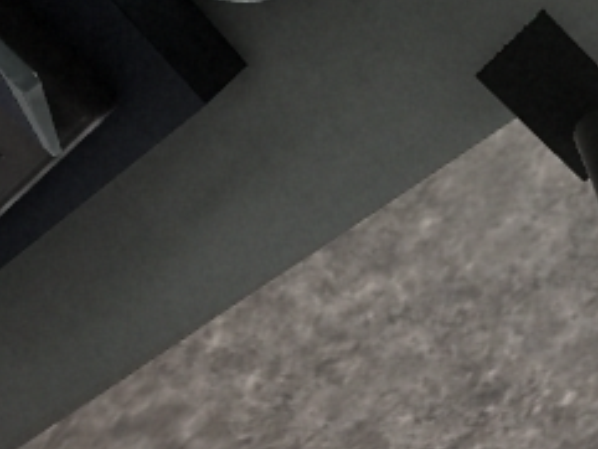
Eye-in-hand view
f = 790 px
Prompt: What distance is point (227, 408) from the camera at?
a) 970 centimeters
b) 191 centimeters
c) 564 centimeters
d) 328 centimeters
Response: b) 191 centimeters

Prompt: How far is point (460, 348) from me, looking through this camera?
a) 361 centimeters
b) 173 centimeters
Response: b) 173 centimeters

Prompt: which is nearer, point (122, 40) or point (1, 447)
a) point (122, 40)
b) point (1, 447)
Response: a) point (122, 40)

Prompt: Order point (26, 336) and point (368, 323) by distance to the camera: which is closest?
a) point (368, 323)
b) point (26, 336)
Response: b) point (26, 336)

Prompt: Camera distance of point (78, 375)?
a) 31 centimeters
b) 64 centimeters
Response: b) 64 centimeters

